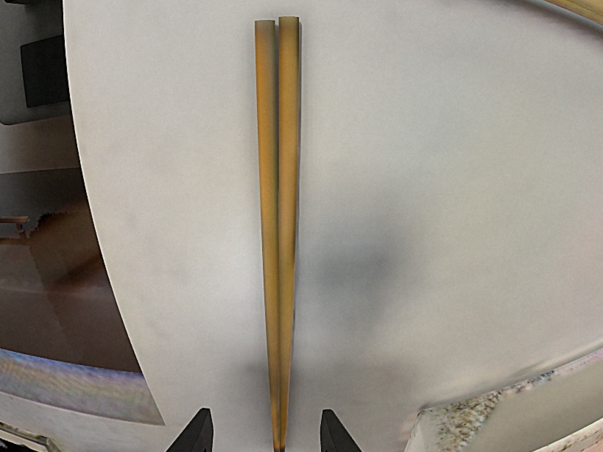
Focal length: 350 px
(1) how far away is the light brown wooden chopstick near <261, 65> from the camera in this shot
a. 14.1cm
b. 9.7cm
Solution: b. 9.7cm
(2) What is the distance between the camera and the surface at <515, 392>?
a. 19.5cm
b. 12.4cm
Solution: a. 19.5cm
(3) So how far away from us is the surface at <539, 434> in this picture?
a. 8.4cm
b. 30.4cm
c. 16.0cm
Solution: c. 16.0cm
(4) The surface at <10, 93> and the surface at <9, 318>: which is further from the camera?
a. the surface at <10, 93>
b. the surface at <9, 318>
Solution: a. the surface at <10, 93>
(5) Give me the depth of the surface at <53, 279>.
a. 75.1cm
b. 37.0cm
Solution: b. 37.0cm
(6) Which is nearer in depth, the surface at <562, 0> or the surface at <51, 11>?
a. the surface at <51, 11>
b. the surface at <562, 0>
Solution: b. the surface at <562, 0>
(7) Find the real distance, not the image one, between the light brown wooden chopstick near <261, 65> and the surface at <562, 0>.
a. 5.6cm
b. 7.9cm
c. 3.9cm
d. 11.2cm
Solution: d. 11.2cm
